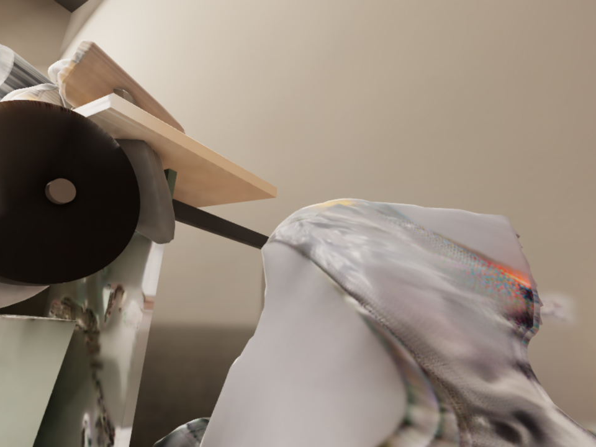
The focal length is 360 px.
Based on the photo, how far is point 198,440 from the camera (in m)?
0.399

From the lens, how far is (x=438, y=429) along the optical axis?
275mm

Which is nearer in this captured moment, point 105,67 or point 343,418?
point 343,418

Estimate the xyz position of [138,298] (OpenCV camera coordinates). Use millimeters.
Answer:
(-228, 110, 538)

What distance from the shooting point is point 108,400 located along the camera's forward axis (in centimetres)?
51.2

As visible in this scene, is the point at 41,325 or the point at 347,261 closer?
the point at 347,261

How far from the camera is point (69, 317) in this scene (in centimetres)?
62.5

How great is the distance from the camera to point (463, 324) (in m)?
0.298

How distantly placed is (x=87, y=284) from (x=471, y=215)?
1.960 ft

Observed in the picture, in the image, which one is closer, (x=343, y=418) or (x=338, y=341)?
(x=343, y=418)

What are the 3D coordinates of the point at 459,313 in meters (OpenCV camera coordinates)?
(0.138, 0.077, 0.303)

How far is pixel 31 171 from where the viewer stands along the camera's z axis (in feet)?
1.243

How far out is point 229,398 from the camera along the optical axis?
34.7cm

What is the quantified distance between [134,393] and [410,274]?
0.408 meters

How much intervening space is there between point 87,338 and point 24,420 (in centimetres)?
12.4

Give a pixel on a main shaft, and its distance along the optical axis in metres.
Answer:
(66, 194), 0.397 metres

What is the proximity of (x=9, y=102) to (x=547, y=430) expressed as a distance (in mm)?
547

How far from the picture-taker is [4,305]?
39.2cm
